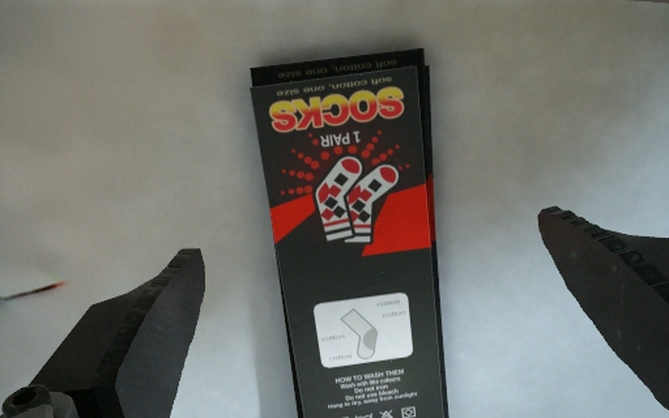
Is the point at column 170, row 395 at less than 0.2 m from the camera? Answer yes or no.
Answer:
Yes.
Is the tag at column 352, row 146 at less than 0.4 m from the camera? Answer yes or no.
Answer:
Yes.
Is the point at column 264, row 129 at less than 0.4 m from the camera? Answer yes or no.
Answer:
Yes.
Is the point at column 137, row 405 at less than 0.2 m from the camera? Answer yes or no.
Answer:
Yes.
